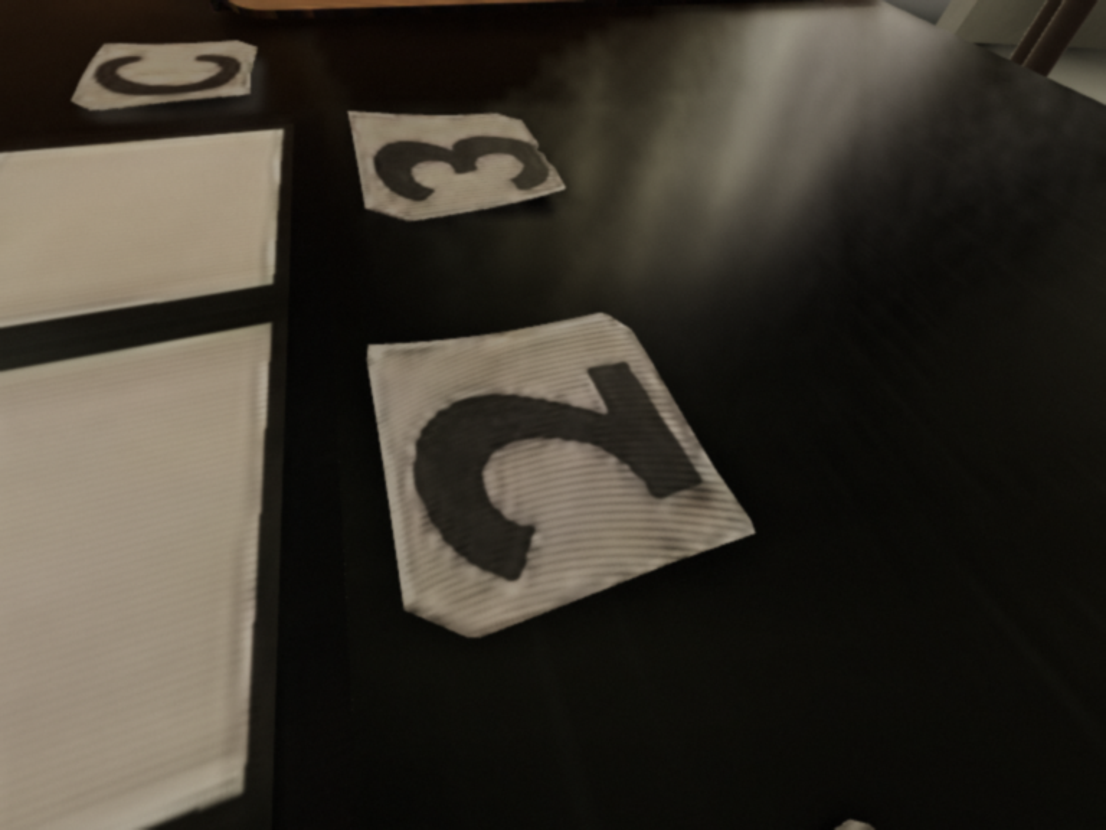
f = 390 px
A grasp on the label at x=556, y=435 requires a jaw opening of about 2.4 inches.
